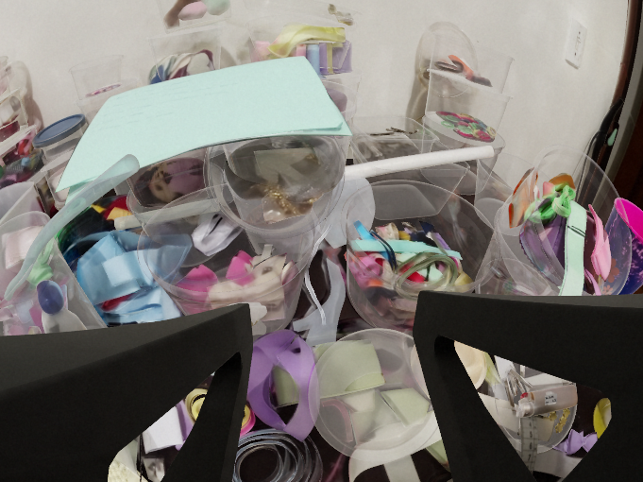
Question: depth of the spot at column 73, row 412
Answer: ~1.3 centimeters.

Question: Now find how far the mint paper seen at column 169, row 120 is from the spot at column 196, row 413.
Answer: ~22.3 centimeters.

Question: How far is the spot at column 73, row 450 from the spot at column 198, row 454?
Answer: ~4.1 centimeters.

